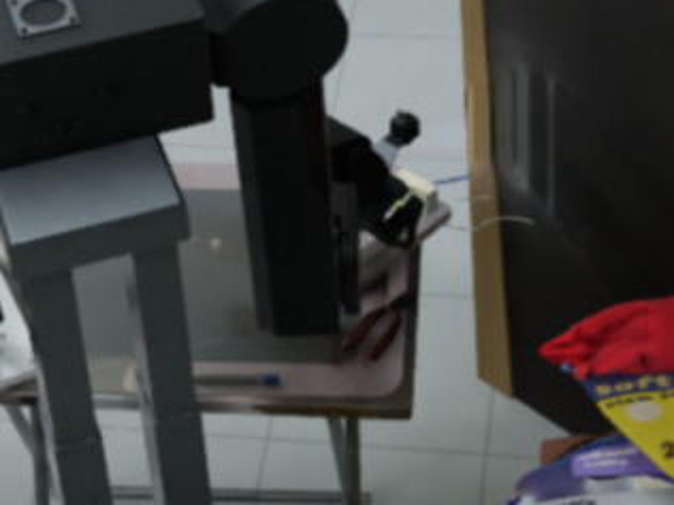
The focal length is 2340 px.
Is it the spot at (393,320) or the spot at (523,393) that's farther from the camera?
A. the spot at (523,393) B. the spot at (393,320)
A
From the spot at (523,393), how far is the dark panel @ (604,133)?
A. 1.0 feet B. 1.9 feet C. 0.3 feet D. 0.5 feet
B
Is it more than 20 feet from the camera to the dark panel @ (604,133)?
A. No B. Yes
A
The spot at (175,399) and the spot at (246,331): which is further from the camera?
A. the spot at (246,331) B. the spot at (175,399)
A
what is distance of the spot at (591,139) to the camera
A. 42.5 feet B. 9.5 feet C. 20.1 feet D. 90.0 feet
B
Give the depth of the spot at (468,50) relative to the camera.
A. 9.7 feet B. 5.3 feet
A
